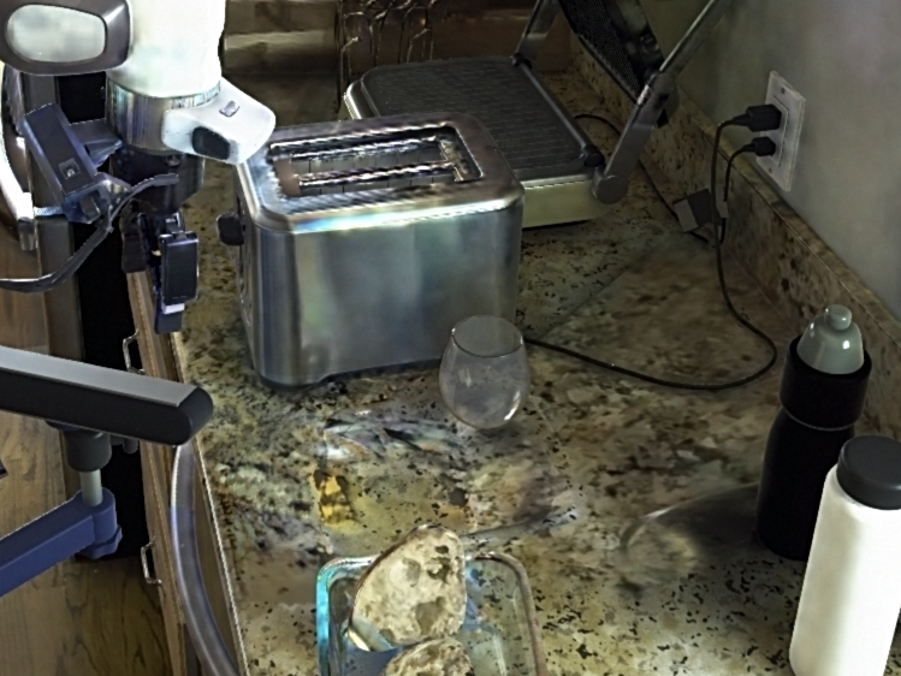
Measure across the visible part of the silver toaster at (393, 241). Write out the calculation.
Real size ≈ 29.2 cm
Edges: (235, 268), (521, 220)
Apparent size = √((521 - 235)² + (268 - 220)²) = 290 px
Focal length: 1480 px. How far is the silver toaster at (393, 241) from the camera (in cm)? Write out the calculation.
Distance = focal length × real size / apparent size = 1480 × 29.2 / 290 = 149.0 cm
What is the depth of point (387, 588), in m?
1.136
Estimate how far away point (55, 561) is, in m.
0.915
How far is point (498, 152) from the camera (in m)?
1.457
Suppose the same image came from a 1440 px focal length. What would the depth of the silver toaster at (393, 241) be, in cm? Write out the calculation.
Distance = focal length × real size / apparent size = 1440 × 29.2 / 290 = 145.0 cm
